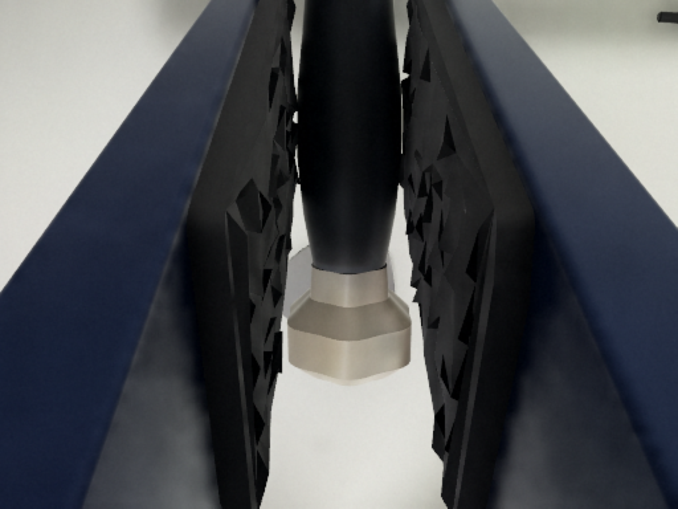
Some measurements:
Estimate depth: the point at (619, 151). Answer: 6 inches
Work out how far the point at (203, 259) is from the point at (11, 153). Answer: 5 inches
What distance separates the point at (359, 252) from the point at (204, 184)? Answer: 2 inches
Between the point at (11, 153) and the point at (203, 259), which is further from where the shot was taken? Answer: the point at (11, 153)
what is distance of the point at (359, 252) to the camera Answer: 3 inches
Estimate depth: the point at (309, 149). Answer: 3 inches
